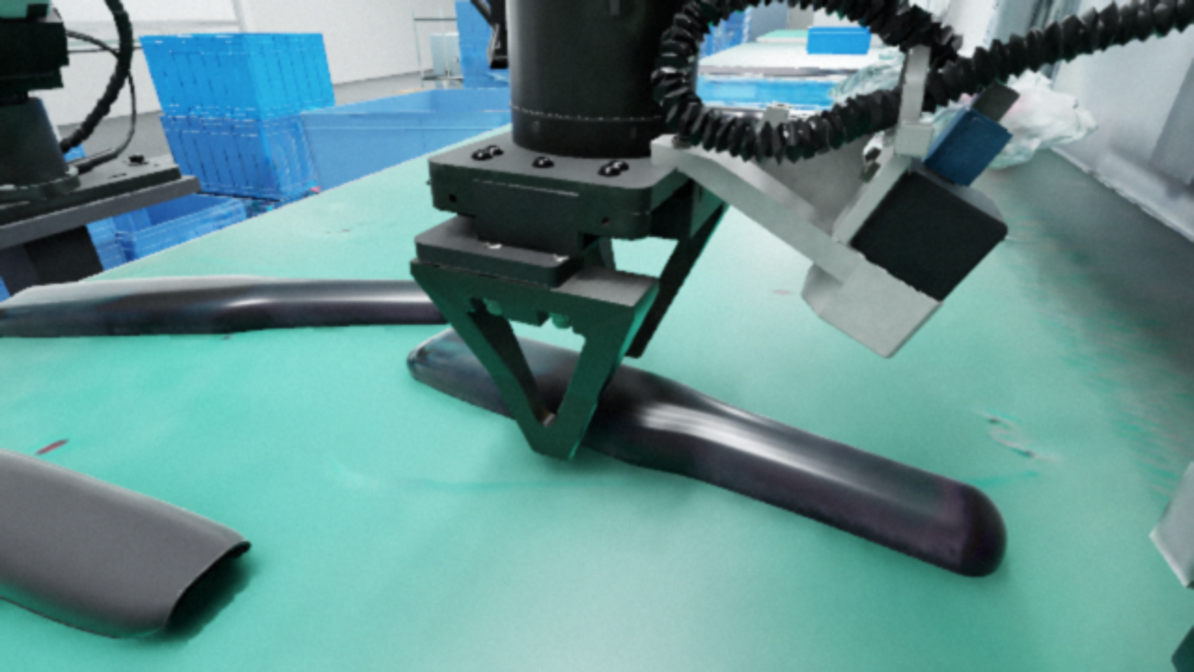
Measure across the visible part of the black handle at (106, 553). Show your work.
True span ≈ 4.1 cm
Endpoints: (80, 630), (128, 489)
Span in pixels = sqrt((128 - 80)^2 + (630 - 489)^2) = 149 px
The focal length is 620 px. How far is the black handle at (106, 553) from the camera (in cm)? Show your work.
Depth = focal length * true span / span in pixels = 620 * 4.1 / 149 = 17.1 cm
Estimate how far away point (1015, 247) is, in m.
0.43
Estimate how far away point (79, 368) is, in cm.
27.3
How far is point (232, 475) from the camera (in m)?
0.21
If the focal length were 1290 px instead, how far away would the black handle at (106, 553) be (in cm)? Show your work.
Depth = focal length * true span / span in pixels = 1290 * 4.1 / 149 = 35.5 cm
